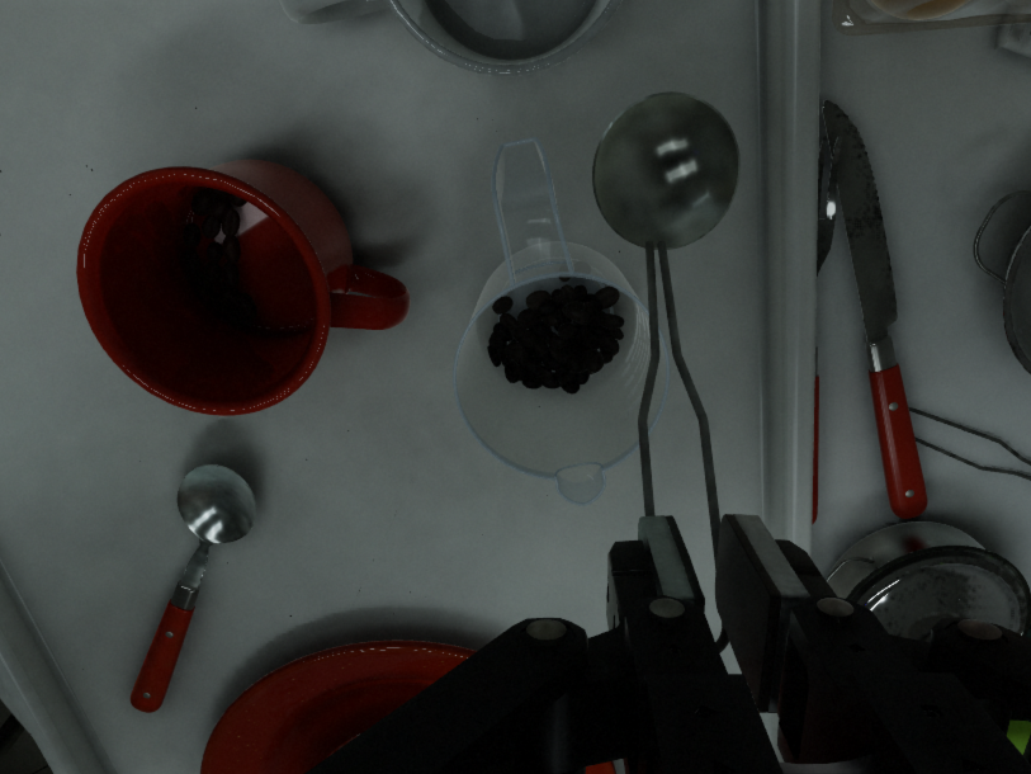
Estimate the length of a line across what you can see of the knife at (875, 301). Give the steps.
Real size ~ 20.1 cm
Edges: (843, 111), (912, 517)
Size in pixels = sqrt((912 - 843)**2 + (517 - 111)**2) = 412 px
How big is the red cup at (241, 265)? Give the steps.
Real size ~ 10.8 cm
Edges: (107, 354), (333, 205)
Size in pixels = sqrt((333 - 107)**2 + (354 - 205)**2) = 271 px
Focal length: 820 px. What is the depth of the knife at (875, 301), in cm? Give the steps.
Depth = focal length * real size / size in pixels = 820 * 20.1 / 412 = 40.0 cm
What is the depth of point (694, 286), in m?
0.378
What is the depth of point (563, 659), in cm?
11.2
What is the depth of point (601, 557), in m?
0.448
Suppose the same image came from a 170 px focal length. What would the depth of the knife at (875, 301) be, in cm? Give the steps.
Depth = focal length * real size / size in pixels = 170 * 20.1 / 412 = 8.3 cm
